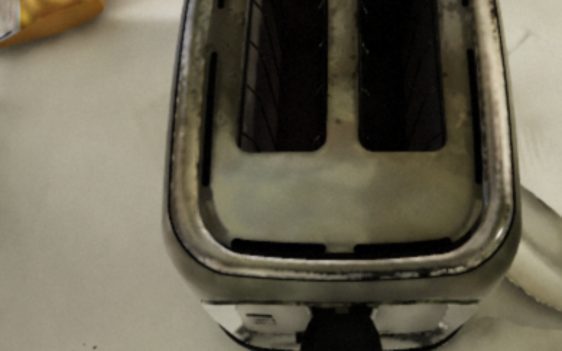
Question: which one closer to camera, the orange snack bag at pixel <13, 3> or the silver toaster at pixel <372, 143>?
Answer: the silver toaster

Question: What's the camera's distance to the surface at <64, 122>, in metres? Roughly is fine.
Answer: 0.42 metres

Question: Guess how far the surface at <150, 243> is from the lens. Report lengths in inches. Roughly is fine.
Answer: 15 inches

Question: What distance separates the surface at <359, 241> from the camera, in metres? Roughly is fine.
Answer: 0.17 metres

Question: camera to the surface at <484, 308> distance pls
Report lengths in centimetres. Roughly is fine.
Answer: 33 centimetres

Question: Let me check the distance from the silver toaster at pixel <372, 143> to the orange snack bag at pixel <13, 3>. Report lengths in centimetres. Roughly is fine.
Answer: 33 centimetres

